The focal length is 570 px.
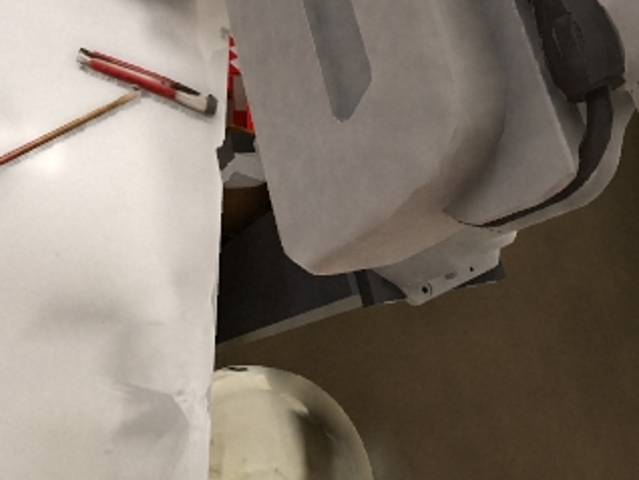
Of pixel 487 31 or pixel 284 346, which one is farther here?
pixel 284 346

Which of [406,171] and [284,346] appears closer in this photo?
[406,171]

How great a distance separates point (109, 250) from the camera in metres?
0.48

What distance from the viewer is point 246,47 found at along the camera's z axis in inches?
6.41

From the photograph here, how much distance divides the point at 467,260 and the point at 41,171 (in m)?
0.40

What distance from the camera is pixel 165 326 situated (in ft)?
1.60

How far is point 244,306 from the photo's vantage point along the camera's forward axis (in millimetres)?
826

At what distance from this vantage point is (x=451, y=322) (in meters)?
1.94

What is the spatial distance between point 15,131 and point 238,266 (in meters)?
0.41

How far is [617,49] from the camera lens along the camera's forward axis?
0.321ft

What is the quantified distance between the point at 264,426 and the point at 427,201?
737 mm

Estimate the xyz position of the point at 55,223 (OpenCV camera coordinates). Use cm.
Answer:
(-22.9, -1.3, 46.3)

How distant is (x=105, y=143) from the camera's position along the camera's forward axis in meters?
0.51

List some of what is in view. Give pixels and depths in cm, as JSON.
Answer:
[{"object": "red utility knife", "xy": [147, 83], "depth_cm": 53.6}]

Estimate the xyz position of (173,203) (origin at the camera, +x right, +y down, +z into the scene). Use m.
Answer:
(-0.142, -0.034, 0.527)

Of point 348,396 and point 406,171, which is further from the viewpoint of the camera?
point 348,396

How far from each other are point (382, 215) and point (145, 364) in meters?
0.40

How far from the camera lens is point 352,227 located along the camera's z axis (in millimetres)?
131
